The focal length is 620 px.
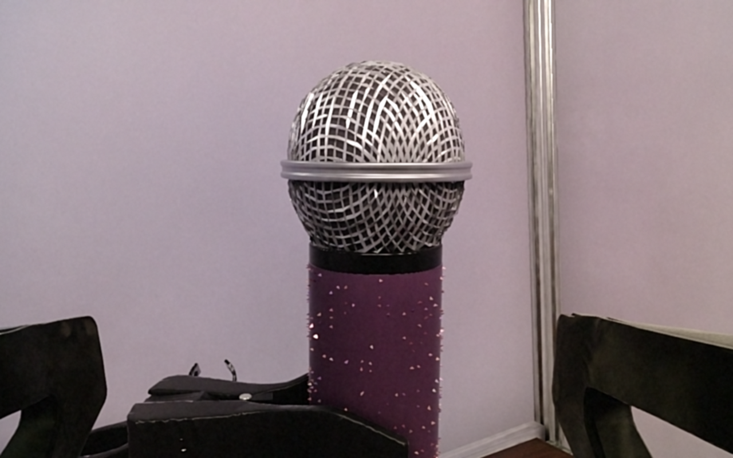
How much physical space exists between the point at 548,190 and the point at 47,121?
596mm

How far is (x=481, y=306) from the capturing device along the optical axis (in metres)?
0.821

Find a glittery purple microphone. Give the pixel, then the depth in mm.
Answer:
(393, 188), 149 mm

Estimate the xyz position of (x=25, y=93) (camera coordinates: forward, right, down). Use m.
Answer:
(0.547, -0.302, -0.120)

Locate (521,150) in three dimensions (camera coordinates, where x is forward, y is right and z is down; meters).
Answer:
(0.838, 0.211, -0.106)

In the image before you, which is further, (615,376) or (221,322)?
(221,322)

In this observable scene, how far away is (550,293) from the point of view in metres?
0.840

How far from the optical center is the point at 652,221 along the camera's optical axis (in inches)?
28.28

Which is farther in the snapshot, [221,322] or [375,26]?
[375,26]

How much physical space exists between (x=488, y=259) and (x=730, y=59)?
14.02 inches

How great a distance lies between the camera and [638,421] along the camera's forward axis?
765 mm

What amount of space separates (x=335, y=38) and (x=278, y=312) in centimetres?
31.2

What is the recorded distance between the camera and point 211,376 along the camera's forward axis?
648 mm

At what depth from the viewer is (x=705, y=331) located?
0.072 meters

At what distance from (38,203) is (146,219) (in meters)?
0.095

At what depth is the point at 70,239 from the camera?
0.573 metres

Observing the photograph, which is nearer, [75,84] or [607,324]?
[607,324]

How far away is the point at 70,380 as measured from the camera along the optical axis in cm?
9.4
